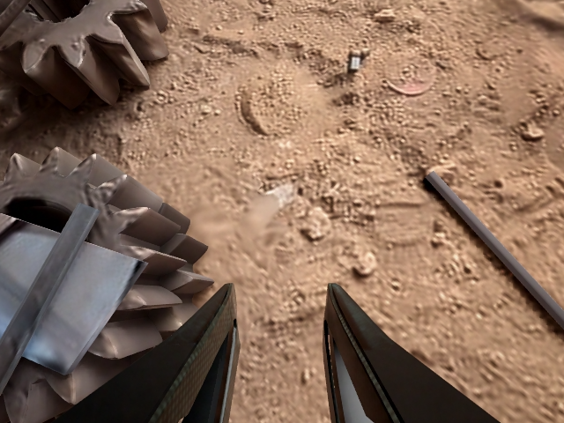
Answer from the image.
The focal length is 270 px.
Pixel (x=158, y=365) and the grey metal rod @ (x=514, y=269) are 11.9 in apart.
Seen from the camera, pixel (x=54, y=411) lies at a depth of 6.2 in.
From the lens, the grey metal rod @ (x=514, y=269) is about 9.7 in away.
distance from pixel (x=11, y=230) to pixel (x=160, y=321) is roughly 4.2 in
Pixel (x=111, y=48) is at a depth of 11.0 in.
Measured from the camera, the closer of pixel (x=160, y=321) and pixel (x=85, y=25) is pixel (x=160, y=321).
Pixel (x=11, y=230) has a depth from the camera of 6.5 in.
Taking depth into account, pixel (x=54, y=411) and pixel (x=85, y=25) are 13.1 in apart.
